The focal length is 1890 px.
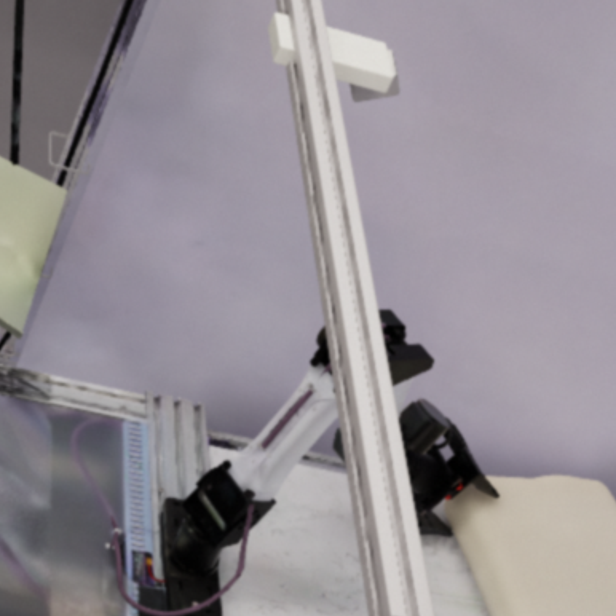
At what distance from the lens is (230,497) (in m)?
2.395

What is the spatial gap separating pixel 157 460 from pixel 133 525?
145 millimetres

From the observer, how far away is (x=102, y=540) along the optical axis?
2469 mm

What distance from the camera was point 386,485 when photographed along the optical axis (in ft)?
3.982

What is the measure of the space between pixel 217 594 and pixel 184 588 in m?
0.091

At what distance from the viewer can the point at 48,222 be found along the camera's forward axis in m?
2.313

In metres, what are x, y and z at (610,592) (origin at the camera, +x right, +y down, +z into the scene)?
(0.425, 0.401, 2.659)

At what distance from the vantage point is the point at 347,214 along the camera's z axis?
142.4 centimetres

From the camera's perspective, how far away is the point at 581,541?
8.904 feet

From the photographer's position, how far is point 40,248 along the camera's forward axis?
229.2cm

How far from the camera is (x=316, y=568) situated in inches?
101.69

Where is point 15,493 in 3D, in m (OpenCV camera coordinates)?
(-0.384, 0.244, 2.471)

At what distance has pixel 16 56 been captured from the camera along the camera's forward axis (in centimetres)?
227.8

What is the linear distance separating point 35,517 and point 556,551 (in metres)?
0.744

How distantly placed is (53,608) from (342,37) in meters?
1.006

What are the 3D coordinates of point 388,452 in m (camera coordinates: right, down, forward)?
(0.053, 0.094, 1.236)
